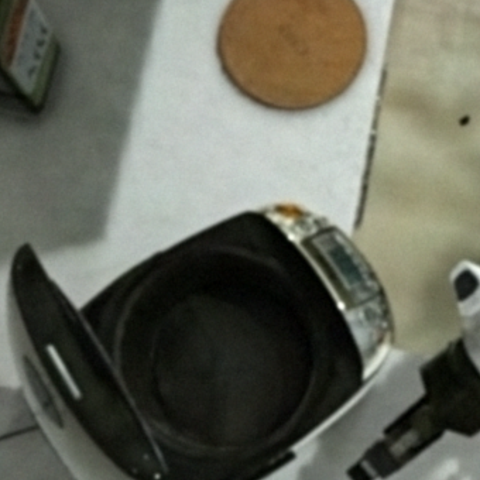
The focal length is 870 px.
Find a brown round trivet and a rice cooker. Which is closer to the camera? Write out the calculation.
Brown round trivet: at (261, 43), depth ≈ 107.6 cm
Rice cooker: at (50, 338), depth ≈ 60.6 cm
Comparison: 60.6 < 107.6
Answer: rice cooker
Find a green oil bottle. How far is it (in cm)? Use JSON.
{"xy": [7, 74], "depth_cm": 95.1}
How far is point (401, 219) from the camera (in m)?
2.02
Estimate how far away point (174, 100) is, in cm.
107.2
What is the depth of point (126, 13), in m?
1.09
